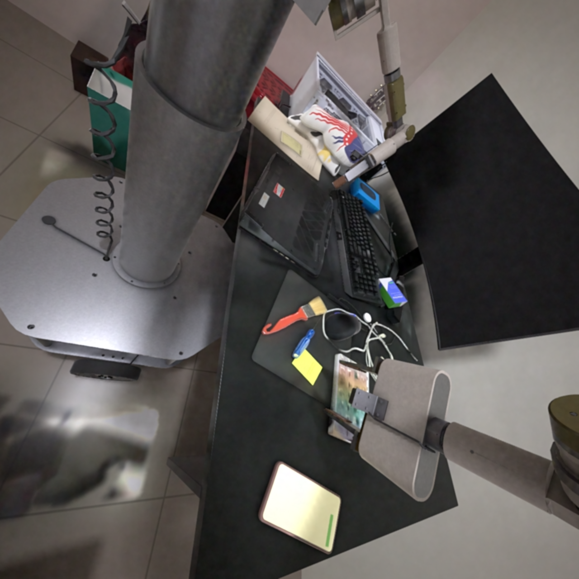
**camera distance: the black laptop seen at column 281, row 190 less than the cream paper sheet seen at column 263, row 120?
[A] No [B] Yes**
[B] Yes

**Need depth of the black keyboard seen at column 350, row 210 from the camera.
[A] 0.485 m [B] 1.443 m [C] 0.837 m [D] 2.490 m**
[C] 0.837 m

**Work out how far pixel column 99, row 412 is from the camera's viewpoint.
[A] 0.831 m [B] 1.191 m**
[A] 0.831 m

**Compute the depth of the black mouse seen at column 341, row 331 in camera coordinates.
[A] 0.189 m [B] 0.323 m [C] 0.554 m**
[C] 0.554 m

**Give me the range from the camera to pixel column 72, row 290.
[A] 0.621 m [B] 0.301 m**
[A] 0.621 m

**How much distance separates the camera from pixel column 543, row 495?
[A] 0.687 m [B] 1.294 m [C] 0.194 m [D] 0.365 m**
[C] 0.194 m

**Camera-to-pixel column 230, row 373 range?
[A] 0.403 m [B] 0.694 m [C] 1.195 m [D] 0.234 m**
[A] 0.403 m

